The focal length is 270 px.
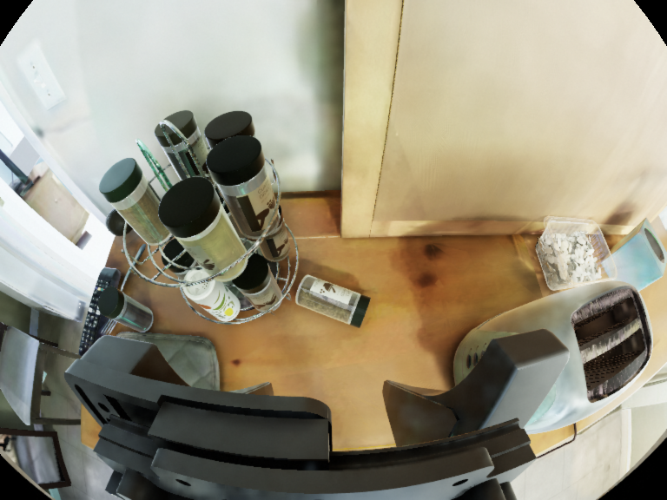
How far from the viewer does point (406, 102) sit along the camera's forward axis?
227 mm

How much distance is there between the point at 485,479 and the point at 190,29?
1.246 ft

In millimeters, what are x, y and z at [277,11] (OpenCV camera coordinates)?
(-59, -250, 200)

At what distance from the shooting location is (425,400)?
83 millimetres

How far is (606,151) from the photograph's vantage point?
0.24 meters

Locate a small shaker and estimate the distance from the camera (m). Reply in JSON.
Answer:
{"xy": [343, 309], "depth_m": 0.326}

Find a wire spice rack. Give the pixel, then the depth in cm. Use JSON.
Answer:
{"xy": [275, 266], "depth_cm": 39.1}

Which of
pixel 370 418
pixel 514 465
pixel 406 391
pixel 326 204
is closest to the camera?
pixel 514 465

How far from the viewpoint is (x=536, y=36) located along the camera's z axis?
14.2 centimetres

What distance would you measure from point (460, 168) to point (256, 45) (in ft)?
0.93

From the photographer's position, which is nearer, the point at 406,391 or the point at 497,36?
the point at 406,391

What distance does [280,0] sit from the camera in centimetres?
18.8

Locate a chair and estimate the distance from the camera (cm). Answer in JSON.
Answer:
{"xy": [54, 349], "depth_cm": 76.1}

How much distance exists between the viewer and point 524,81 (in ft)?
0.61

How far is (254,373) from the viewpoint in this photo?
0.32 m

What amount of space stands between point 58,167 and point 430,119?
66.2 cm

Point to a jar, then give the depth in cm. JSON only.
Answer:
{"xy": [139, 219], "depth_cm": 20.7}

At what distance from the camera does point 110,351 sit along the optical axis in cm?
4.3

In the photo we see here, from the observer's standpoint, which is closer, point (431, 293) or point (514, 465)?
point (514, 465)

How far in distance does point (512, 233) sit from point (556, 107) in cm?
27.0

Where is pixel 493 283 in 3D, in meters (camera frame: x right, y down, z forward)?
(0.261, 0.054, 0.383)
